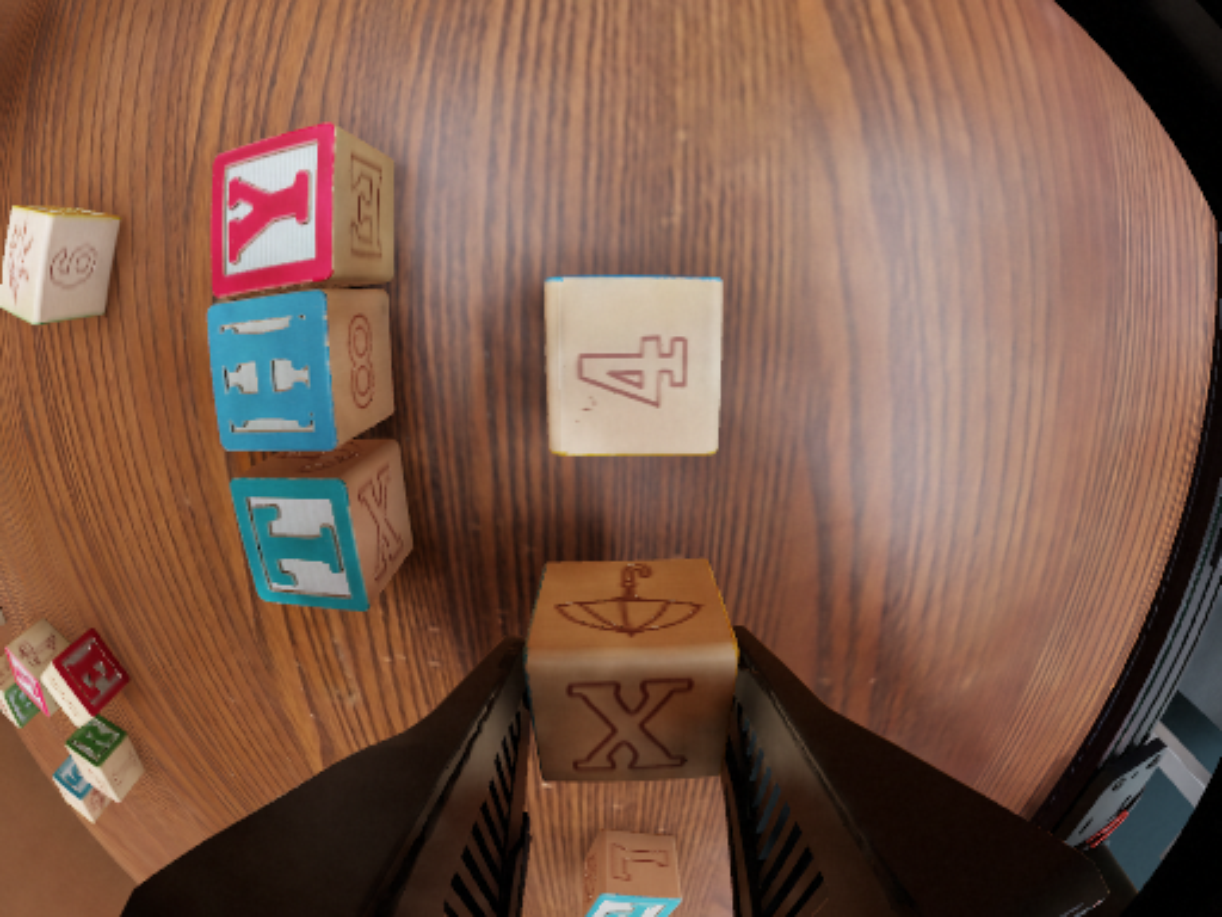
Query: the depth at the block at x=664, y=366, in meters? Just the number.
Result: 0.085
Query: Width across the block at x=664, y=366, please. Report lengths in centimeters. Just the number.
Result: 2.9
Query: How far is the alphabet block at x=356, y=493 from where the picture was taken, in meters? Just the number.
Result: 0.096
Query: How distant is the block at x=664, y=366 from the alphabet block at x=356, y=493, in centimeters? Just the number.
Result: 6.4
